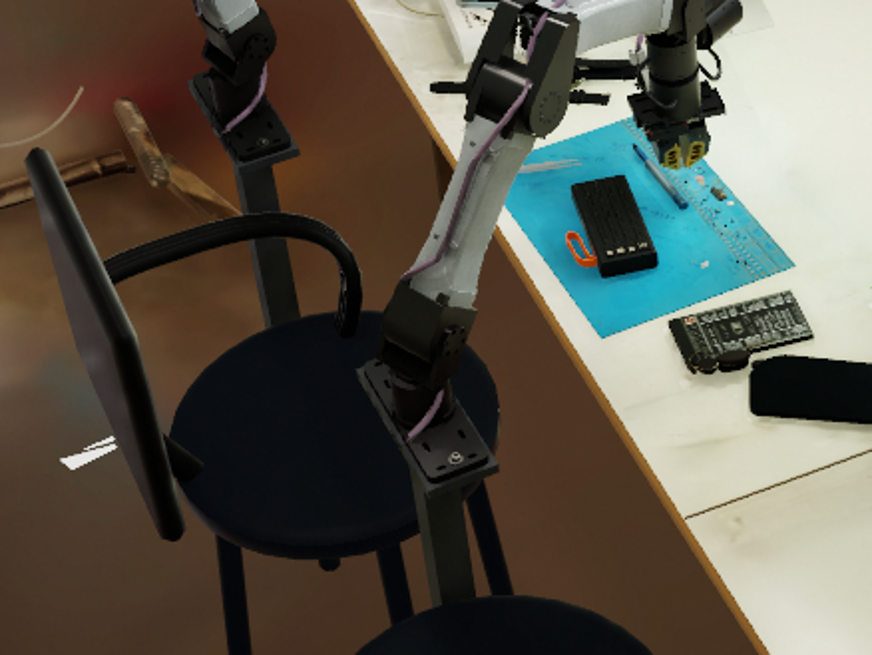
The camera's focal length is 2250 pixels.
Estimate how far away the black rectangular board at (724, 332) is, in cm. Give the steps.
Actual size ≈ 14.6 cm
Endpoints: (676, 345), (802, 314)
Size in the image = √((802 − 676)² + (345 − 314)²) = 130 px
Depth = focal length × actual size / size in the image = 2250 × 14.6 / 130 = 252.7 cm
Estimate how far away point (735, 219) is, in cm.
263.7
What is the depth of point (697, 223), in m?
2.636
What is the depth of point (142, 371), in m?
2.367
